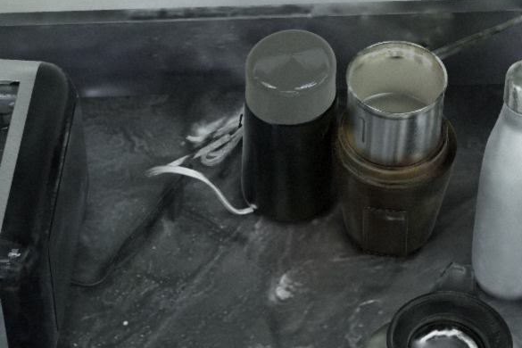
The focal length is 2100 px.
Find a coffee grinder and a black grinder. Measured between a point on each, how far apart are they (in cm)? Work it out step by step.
Coffee grinder: pixel (373, 216), depth ≈ 188.3 cm
Black grinder: pixel (301, 167), depth ≈ 191.4 cm
Difference across the image ≈ 7.8 cm
Depth difference = 191.4 - 188.3 = 3.1 cm
Total distance = sqrt(difference across the image^2 + depth difference^2) = sqrt(7.8^2 + 3.1^2) = 8.4 cm
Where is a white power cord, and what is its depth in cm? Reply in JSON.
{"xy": [222, 142], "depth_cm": 200.1}
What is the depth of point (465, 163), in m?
2.019
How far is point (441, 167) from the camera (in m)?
1.864
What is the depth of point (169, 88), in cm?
207.1
